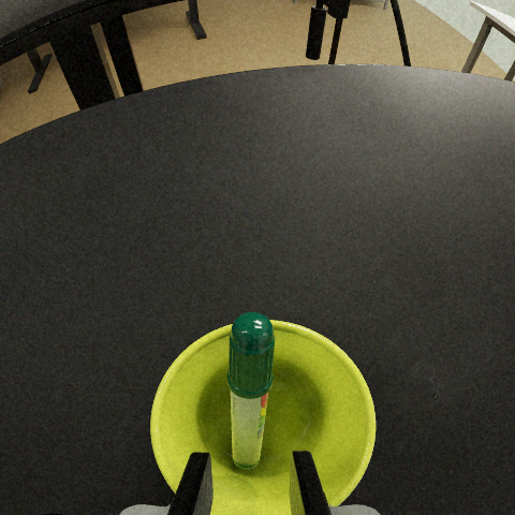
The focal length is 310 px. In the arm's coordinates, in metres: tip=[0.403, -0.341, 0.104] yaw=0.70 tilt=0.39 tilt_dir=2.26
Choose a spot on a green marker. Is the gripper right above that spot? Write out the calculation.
Green marker: pixel (251, 443)
Spot straight below the gripper: (252, 447)
Offset right in the image ≈ 0.000 m
Offset up in the image ≈ 0.003 m
Image right, in the arm's axes = (cos(yaw), sin(yaw)) = (cos(0.70), sin(0.70)) = (0.765, 0.644)
Image up, in the arm's axes = (-sin(yaw), cos(yaw)) = (-0.644, 0.765)
Move = offset right * image right + offset up * image up = 0.000 * (0.765, 0.644) + 0.003 * (-0.644, 0.765) = (-0.002, 0.002) m
Target = tip + move = (0.403, -0.341) + (-0.002, 0.002) = (0.401, -0.339) m
Length of the move = sqrt((-0.002)^2 + 0.002^2) = 0.003 m
Lined up (within 0.02 m)? 0.003 < 0.02, so yes
